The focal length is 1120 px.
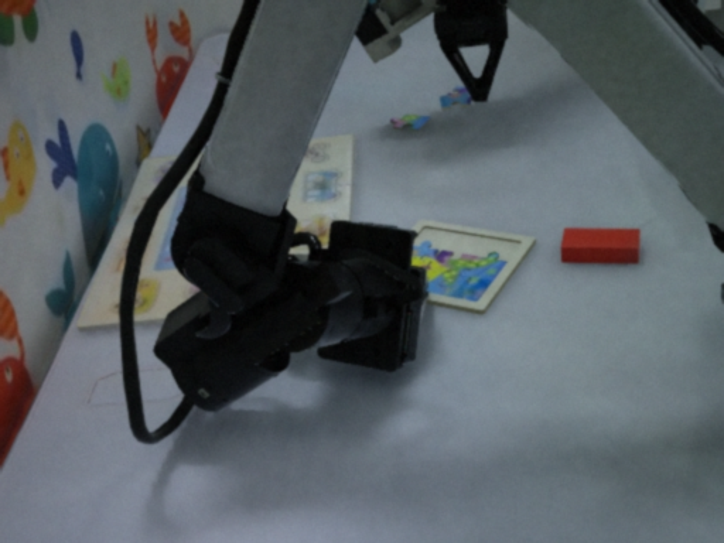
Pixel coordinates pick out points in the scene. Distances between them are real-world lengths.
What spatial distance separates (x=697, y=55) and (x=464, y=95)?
52.3 cm

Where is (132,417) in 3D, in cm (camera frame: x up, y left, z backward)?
(-9.0, 14.1, -68.8)

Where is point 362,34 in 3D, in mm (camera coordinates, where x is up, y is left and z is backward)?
(226, -1, -1070)

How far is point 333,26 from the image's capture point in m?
0.595

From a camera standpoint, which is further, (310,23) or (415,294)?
(415,294)

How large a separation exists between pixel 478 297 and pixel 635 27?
324 mm

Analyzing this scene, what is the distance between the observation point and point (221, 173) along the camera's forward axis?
25.24 inches

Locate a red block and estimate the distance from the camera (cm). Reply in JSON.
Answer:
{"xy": [588, 250], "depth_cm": 88.6}

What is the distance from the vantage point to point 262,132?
0.631 meters

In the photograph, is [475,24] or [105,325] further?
[475,24]

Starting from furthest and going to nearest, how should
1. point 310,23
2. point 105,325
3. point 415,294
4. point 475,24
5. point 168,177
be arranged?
point 475,24, point 105,325, point 415,294, point 168,177, point 310,23

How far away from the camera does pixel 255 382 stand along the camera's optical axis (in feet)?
2.399

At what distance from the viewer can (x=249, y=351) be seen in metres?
0.712

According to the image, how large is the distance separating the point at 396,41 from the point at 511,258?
0.928 ft

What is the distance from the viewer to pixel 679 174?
0.624 meters

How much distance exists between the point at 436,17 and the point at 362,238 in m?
0.321

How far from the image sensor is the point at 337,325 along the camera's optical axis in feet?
2.312

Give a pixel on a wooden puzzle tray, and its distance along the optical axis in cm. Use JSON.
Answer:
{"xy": [439, 235], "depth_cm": 95.5}

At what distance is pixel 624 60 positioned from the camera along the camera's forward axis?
23.24 inches
